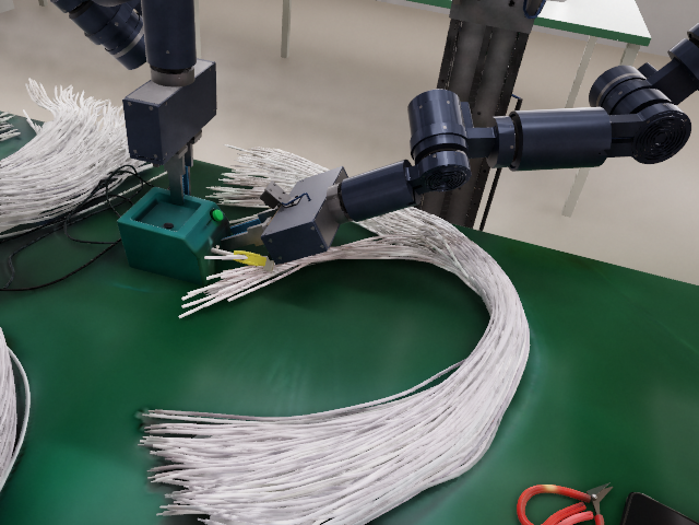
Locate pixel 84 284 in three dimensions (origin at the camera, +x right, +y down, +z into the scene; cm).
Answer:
(-33.6, 2.8, 74.3)

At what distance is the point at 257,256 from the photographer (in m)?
0.757

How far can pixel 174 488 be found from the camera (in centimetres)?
54.2

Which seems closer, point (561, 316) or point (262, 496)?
point (262, 496)

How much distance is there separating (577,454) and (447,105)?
1.363ft

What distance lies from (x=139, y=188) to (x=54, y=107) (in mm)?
251

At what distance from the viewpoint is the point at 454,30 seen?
1040 mm

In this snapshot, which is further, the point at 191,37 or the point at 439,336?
the point at 439,336

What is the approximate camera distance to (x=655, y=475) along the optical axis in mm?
611

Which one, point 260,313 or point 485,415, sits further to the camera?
point 260,313

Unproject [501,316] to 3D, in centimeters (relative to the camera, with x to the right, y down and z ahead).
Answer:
(18.7, 6.6, 71.9)

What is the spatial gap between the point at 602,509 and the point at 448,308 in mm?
299

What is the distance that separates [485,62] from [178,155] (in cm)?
63.6

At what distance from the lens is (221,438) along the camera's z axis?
0.588 meters

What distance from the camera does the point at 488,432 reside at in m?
0.616

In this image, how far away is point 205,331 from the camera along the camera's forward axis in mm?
702

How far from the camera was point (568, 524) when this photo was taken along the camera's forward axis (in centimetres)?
55.1

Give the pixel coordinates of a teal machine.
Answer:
[193,229]
